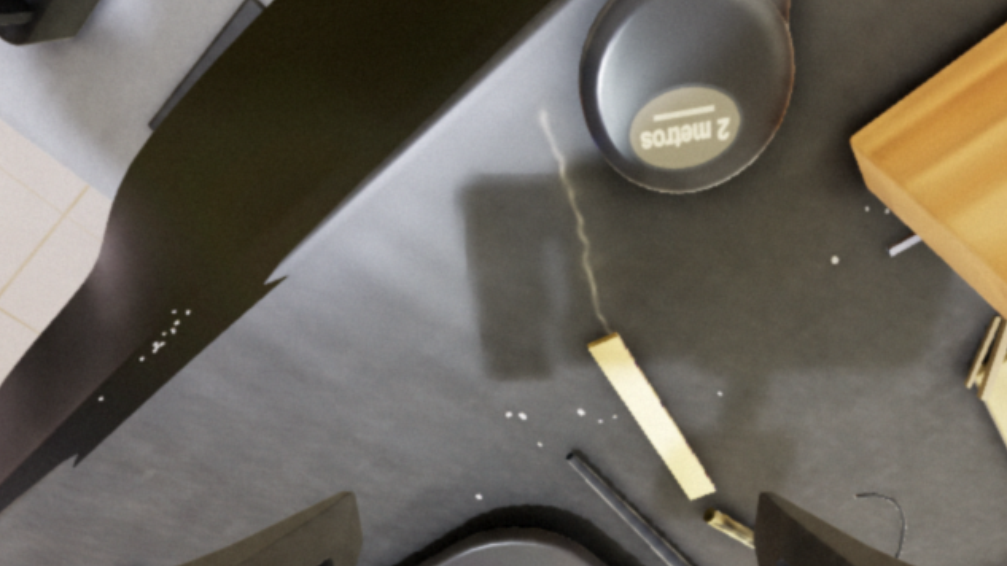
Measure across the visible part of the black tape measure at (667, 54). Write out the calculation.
Actual size ≈ 4.8 cm
Edges: (580, 56), (793, 53)
Apparent size = √((793 - 580)² + (56 - 53)²) = 213 px
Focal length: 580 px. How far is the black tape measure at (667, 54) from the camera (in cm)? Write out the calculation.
Depth = focal length · actual size / apparent size = 580 · 4.8 / 213 = 13.1 cm
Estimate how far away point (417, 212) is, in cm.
16.7
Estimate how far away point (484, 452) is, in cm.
22.1
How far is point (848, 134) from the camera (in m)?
0.161
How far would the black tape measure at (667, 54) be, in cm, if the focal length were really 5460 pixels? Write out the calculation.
Depth = focal length · actual size / apparent size = 5460 · 4.8 / 213 = 123.0 cm
